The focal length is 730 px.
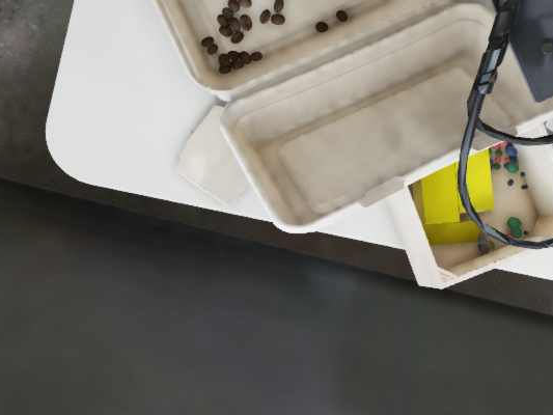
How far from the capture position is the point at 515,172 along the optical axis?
0.62 m

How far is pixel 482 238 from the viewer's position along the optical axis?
0.61 metres

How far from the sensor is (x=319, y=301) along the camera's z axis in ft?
2.82

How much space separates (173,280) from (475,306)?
36.2cm

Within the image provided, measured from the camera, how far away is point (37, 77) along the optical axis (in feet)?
4.35

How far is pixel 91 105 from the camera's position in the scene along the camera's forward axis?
0.60m

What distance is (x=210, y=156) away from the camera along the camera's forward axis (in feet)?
1.96

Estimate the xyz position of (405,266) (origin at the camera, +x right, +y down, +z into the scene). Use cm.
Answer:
(23.9, 10.9, 135.6)

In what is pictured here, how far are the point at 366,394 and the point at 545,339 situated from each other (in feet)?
0.74

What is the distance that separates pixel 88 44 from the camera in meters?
0.61

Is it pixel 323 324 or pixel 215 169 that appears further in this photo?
pixel 323 324

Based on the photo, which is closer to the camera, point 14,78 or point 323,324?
point 323,324

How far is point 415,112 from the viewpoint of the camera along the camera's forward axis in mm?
555

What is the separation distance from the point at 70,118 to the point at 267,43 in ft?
0.58

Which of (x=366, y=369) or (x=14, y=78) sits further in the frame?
(x=14, y=78)

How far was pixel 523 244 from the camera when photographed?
1.579 feet

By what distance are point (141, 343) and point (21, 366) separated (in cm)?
13.6

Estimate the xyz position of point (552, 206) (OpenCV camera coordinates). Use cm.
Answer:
(22.4, 0.0, 59.3)

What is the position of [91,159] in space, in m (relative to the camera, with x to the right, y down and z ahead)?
(-0.152, -0.040, 0.601)

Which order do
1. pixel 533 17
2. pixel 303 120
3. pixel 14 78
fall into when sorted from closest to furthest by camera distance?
pixel 533 17 < pixel 303 120 < pixel 14 78

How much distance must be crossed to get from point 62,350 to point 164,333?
0.12 m

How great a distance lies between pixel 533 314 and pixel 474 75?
0.42 m

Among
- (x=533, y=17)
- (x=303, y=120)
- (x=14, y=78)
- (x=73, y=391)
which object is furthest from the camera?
(x=14, y=78)
